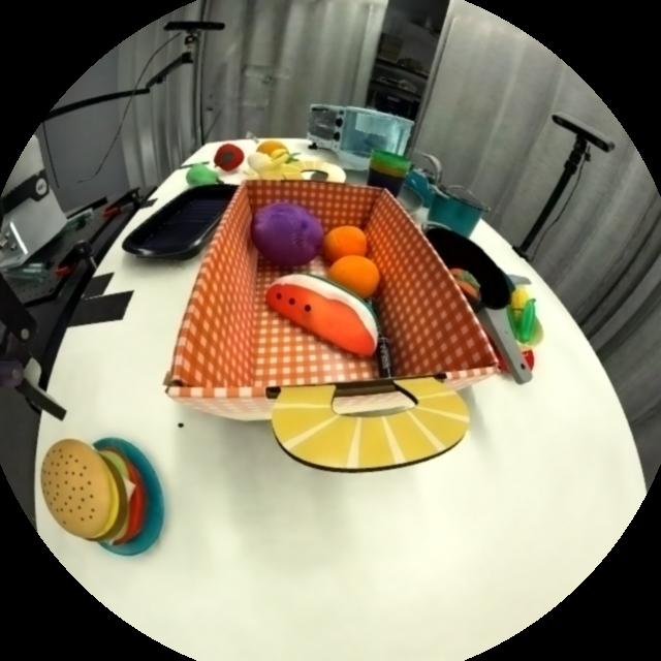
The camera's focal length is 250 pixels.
closer to viewer the burger tomato at (138, 516) vs the black roasting pan at (197, 216) - The burger tomato
depth at the watermelon slice plush at (309, 295) - 22.0 cm
the purple plush at (291, 235) distance from viewpoint - 22.6 cm
camera-to-toy hamburger at (101, 488) distance - 7.7 cm
the point at (367, 420) range from camera - 8.2 cm
more distant: the point at (154, 288) or the point at (312, 546) - The point at (154, 288)
